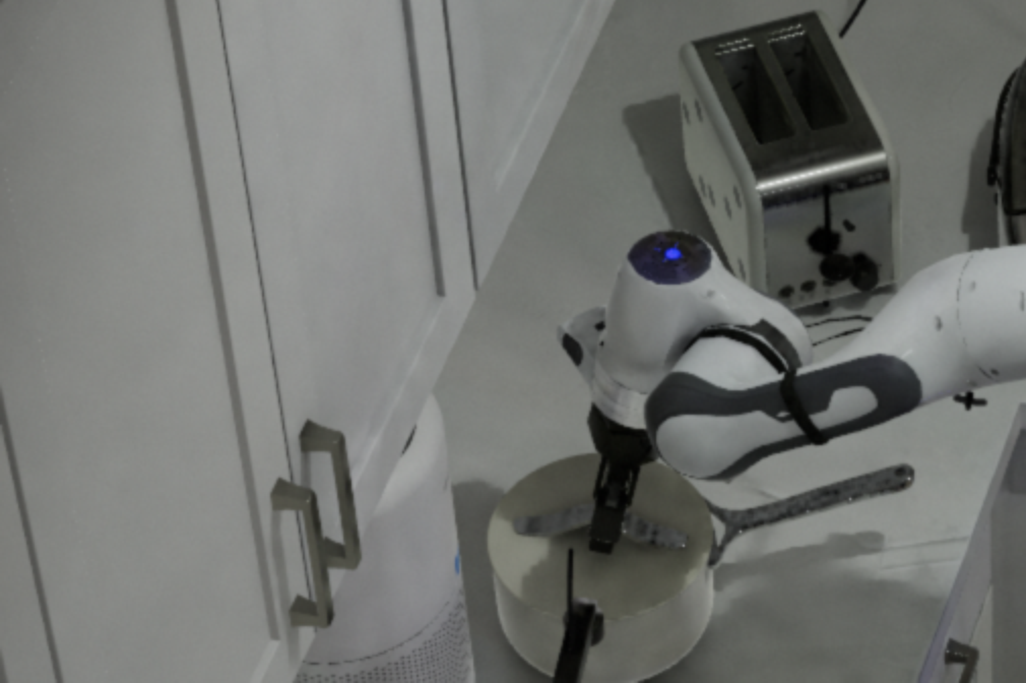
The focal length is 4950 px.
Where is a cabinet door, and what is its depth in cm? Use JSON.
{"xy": [366, 379], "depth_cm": 385.0}
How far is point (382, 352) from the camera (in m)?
3.88
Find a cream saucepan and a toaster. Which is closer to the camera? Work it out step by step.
Cream saucepan: pixel (669, 623), depth ≈ 440.5 cm
Toaster: pixel (752, 112), depth ≈ 485.2 cm
Comparison: 440.5 < 485.2
Answer: cream saucepan
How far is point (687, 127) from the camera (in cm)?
484.0
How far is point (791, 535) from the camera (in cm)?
458.0
